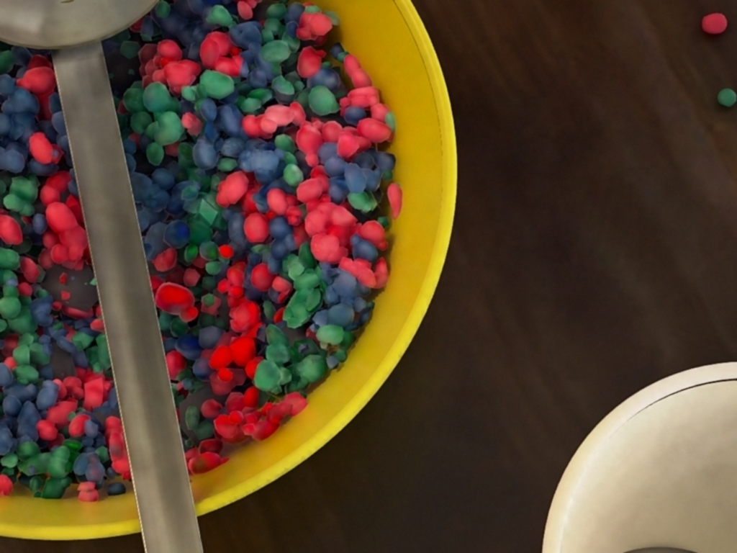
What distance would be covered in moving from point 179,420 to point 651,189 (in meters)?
0.143

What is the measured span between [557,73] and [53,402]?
0.540ft

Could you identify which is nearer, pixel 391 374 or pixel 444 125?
pixel 444 125

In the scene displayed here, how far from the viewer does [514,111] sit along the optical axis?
1.962 feet

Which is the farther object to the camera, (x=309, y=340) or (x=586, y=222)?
(x=586, y=222)

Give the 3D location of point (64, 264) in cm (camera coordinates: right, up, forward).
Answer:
(-7.4, 0.3, 55.3)

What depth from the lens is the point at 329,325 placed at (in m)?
0.528

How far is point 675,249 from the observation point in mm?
588

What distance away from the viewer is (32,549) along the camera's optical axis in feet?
1.820

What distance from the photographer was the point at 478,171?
1.943 feet

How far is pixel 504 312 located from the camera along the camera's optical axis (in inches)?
22.83

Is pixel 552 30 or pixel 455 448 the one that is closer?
pixel 455 448

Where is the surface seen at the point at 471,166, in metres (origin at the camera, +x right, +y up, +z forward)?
(0.027, 0.029, 0.592)

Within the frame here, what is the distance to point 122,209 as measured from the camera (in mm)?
523

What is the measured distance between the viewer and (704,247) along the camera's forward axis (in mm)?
588

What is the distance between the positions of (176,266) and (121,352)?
5.6 centimetres

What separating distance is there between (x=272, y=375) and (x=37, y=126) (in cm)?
8.6

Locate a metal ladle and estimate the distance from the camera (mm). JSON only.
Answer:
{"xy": [116, 235], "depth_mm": 520}
